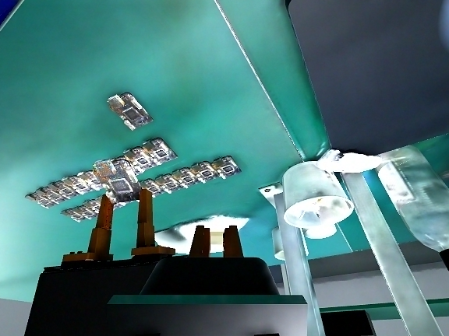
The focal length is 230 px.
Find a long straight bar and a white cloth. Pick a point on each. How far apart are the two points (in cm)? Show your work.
Long straight bar: at (369, 214), depth ≈ 35.4 cm
White cloth: at (366, 162), depth ≈ 34.2 cm
Offset across the image ≈ 8.0 cm
Depth offset = 35.4 - 34.2 = 1.2 cm
Straight-line distance = √(offset across the image² + depth offset²) = √(8.0² + 1.2²) = 8.1 cm
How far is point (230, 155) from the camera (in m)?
0.383
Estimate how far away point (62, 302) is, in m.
0.189
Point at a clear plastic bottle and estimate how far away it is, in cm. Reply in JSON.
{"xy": [438, 216], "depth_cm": 28.6}
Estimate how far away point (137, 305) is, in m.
0.031
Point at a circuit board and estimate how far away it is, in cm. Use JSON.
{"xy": [119, 179], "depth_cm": 22.7}
